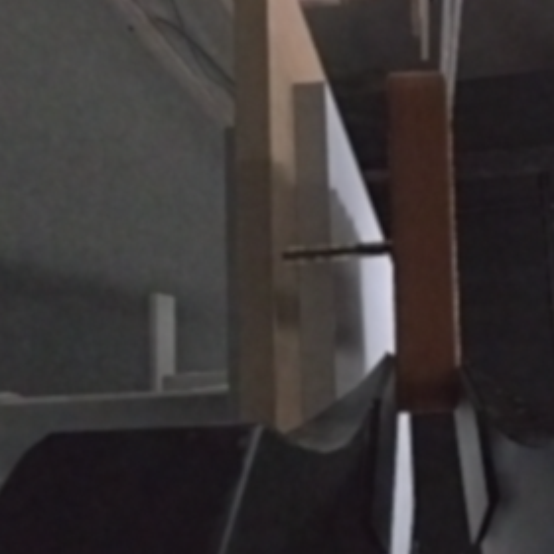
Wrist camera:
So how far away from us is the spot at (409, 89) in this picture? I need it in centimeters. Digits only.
12.8

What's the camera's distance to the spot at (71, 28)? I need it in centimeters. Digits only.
97.7

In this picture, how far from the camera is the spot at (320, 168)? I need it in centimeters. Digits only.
21.3

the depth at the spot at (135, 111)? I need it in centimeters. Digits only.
110.2

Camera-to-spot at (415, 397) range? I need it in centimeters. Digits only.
10.7

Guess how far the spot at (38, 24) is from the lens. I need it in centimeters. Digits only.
91.1

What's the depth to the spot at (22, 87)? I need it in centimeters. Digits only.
86.1

